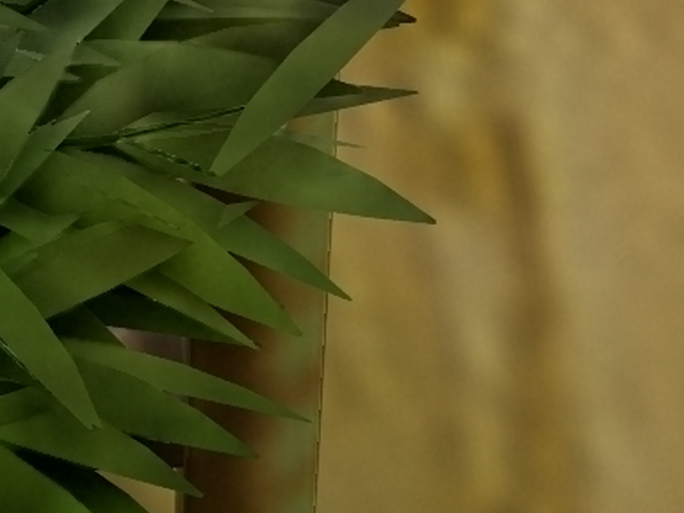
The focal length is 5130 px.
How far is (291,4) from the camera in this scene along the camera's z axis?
1.956 feet

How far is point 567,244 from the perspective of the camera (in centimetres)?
110.7

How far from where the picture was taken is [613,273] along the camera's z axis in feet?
3.614

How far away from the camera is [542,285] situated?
43.24 inches

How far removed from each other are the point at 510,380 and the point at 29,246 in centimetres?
51.2

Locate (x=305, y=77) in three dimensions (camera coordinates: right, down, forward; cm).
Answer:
(-0.4, -2.0, 56.8)

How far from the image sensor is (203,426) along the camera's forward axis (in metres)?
0.550

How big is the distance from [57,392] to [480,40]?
2.013ft

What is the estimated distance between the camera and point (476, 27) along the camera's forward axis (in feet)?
3.773

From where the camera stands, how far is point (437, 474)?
106.2 centimetres

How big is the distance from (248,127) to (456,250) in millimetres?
542

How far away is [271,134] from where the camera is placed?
562 millimetres

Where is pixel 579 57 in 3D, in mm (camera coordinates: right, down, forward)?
(53, -44, 1145)

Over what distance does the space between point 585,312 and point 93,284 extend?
20.98 inches

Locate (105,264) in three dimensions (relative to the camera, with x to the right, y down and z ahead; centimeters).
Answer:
(-2.6, 0.1, 57.0)

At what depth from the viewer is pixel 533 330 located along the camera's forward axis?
1090 mm
